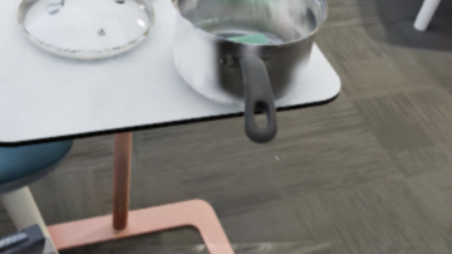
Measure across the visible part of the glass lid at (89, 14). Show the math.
Real size ~ 16.6 cm
Endpoints: (17, 14), (154, 14)
Size in pixels = 154 - 17 = 137 px
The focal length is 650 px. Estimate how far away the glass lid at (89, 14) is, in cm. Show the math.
Distance from the camera = focal length * real size / size in pixels = 650 * 16.6 / 137 = 78.8 cm
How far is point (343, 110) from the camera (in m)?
1.724
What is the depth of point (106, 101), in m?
0.717
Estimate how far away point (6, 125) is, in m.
0.670
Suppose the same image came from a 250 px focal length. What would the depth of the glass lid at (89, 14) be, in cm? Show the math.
Distance from the camera = focal length * real size / size in pixels = 250 * 16.6 / 137 = 30.3 cm
